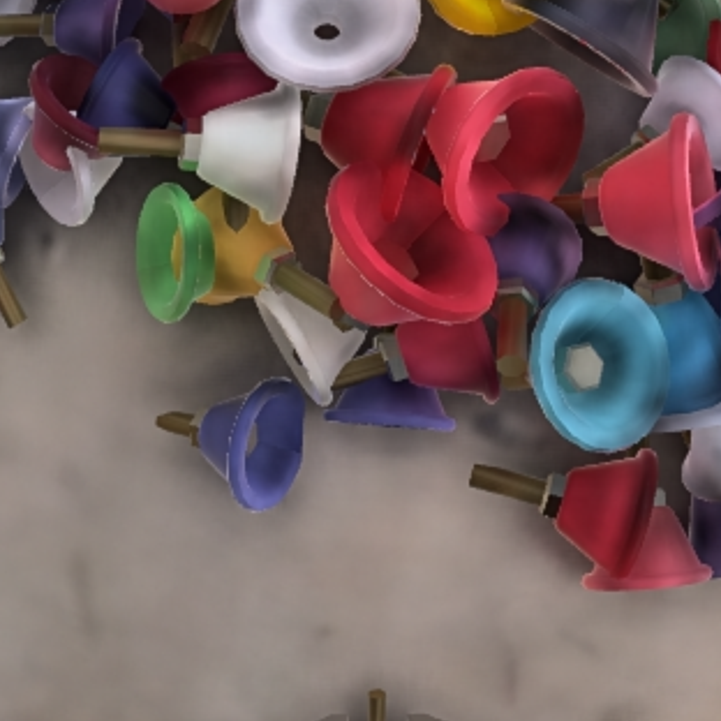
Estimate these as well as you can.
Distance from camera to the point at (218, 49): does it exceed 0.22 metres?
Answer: no
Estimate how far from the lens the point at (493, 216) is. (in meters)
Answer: 0.092 metres from the camera.
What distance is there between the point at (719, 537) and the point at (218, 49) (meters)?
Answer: ~0.127 metres
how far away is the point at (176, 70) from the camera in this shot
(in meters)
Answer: Somewhere near 0.085 metres.
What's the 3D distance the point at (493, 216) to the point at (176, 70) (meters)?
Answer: Approximately 0.051 metres.
